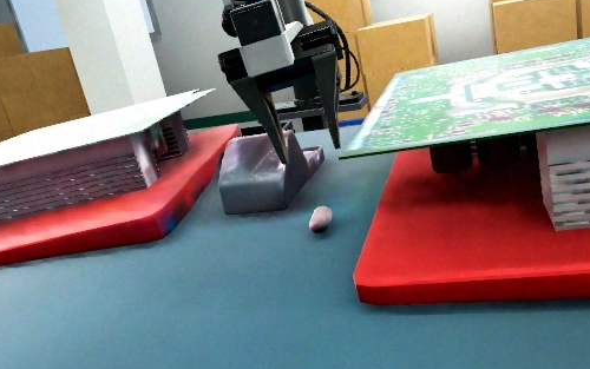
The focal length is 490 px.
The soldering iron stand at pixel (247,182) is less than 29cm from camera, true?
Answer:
Nope.
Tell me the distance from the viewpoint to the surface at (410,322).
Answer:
Estimated at 27.3cm.
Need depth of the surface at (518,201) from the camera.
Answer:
34.1cm.
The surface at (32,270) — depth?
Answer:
The camera is 47.3cm from the surface at (32,270).
